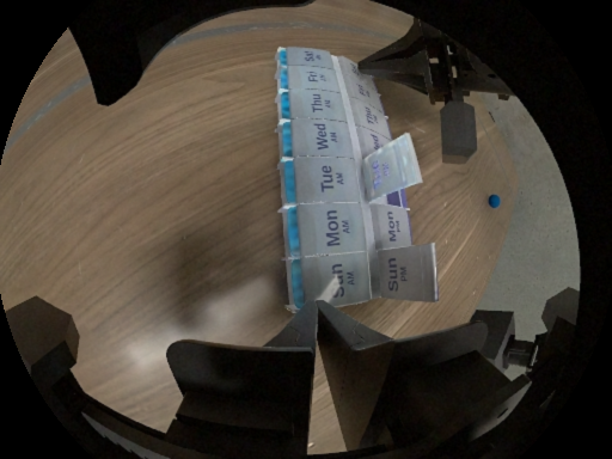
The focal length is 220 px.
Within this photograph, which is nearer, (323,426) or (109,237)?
(109,237)

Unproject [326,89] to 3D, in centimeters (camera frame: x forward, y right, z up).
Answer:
(14.8, 1.7, 11.4)

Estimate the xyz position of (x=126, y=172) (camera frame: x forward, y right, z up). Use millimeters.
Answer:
(109, -125, 40)

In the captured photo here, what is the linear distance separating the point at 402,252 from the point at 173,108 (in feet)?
0.632

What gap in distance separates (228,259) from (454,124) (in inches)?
6.89

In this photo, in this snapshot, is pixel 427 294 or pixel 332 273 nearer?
pixel 427 294

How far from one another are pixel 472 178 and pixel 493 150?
246mm

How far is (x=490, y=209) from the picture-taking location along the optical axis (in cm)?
28.7

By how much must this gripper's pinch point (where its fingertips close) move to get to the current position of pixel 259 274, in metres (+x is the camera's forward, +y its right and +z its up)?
(0.029, -0.034, 0.012)

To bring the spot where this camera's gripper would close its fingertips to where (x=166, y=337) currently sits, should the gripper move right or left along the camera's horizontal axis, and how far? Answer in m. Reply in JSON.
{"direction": "left", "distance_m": 0.093}

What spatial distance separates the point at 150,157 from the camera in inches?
4.63

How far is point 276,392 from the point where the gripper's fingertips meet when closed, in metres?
0.074

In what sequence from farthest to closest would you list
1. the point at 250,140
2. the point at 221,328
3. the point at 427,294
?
the point at 250,140 > the point at 221,328 > the point at 427,294

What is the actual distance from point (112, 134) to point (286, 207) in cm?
15.1

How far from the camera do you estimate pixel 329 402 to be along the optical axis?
0.440 feet

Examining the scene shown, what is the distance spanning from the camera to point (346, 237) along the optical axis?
0.131 metres

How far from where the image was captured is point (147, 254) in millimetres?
110

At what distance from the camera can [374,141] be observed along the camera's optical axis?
15.6cm

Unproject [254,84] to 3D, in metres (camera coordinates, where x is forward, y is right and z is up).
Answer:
(0.156, -0.046, 0.128)

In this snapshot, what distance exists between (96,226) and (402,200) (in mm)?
236

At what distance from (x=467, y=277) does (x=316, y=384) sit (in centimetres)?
23.1

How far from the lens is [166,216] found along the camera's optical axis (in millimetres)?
118

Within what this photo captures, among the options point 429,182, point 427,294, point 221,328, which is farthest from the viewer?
point 429,182

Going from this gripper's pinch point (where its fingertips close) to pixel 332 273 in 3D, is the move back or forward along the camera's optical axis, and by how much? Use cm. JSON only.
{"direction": "forward", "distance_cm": 2.0}

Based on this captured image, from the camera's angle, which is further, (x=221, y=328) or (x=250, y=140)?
(x=250, y=140)

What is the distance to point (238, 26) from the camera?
162 mm

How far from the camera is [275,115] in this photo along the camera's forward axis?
0.158 m
